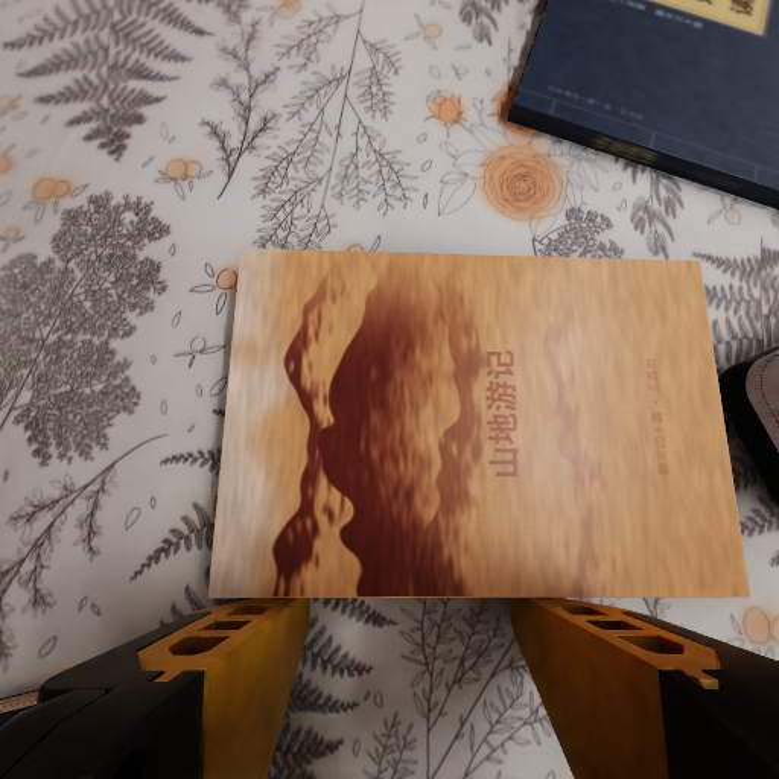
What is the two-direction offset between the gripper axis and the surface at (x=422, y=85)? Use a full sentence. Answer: Aligning the claw with the surface at (x=422, y=85) in the end effector's frame takes 0.9 cm to the right and 24.1 cm up.
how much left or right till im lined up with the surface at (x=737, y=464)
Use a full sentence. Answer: The arm's lateral step to align the jaws with the surface at (x=737, y=464) is 14.2 cm to the right.
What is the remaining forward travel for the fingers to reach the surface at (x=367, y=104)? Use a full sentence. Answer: The approach depth from the fingertips to the surface at (x=367, y=104) is about 0.7 cm.
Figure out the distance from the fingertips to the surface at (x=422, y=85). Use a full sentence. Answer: The separation between the fingertips and the surface at (x=422, y=85) measures 24.1 cm.
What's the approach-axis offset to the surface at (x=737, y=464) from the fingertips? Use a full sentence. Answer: In the pointing direction, the distance still to close between the jaws and the surface at (x=737, y=464) is 0.6 cm.
